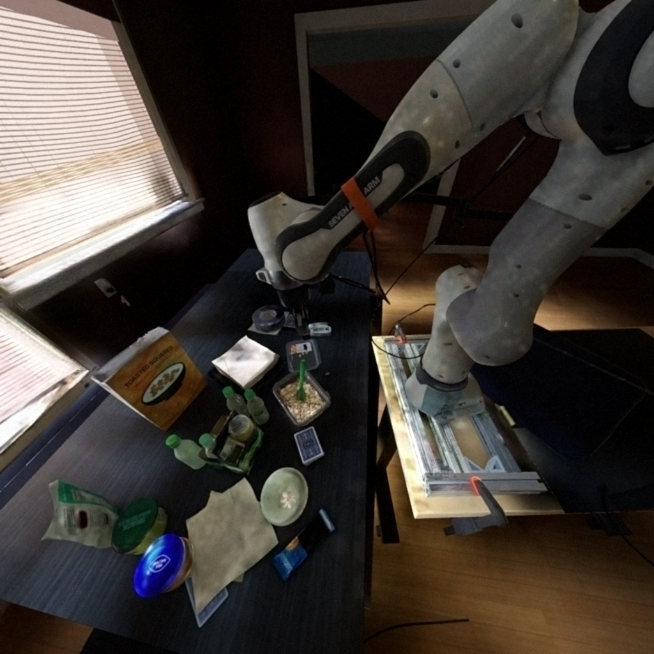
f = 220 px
Given point (408,559) and the blue lid @ (165,562), return the one closer to the camera. the blue lid @ (165,562)
For this image, is the beige napkins @ (230,518) less than 20 centimetres away from the camera? Write 1 for yes and 0 for no. 0
Which object, point (114,344) or the green cardboard bottle carrier @ (242,466), has more distance to the camera? Probably point (114,344).
Kindly provide the distance between the beige napkins @ (230,518) and point (47,333). Straight line: 123.9 centimetres.
Guess how far the cereal box @ (136,370) is from the lens. It's roughly 60.0 centimetres from the lens.
Which lies at a shorter distance from the camera: point (92,503) or point (149,320)? Point (92,503) sits closer.
Checking: how far is point (47,333) from my camera right now? The depth is 102.2 centimetres.
Depth estimate for point (324,531), please. Its depth is about 52.9 centimetres.
